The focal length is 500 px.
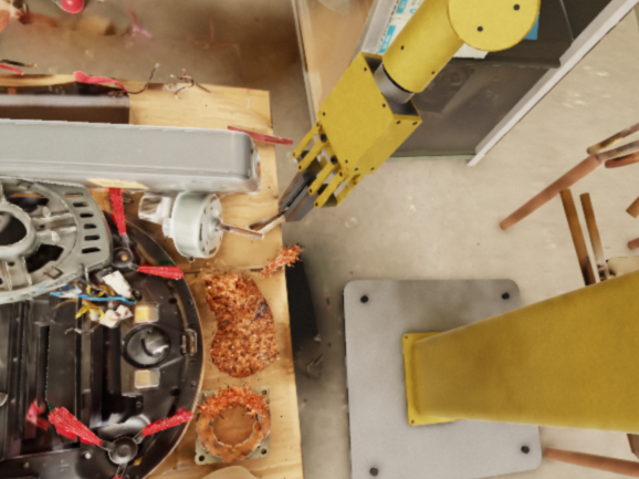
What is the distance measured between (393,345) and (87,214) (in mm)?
695

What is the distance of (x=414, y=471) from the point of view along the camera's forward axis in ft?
3.312

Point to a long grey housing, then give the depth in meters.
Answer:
(205,162), 0.546 meters

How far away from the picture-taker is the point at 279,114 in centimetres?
123.9

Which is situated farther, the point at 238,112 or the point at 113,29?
the point at 113,29

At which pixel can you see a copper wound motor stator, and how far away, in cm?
(245, 395), 58.0 cm

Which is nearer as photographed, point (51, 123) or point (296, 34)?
point (51, 123)

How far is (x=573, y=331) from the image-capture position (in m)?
0.523

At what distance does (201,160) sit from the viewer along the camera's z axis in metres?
0.546

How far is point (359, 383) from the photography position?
1.049m

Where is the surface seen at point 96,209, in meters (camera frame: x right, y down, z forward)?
(-0.222, -0.029, 0.573)

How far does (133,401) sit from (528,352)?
471 mm

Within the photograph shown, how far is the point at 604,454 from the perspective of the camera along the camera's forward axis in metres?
1.099

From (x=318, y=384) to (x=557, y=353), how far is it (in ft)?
1.998

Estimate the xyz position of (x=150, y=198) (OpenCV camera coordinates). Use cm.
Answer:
(-18.9, -4.6, 63.8)

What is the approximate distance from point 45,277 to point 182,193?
0.155 m

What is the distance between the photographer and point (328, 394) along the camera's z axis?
3.478ft

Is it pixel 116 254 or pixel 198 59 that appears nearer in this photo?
pixel 116 254

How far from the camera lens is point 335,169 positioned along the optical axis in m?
0.566
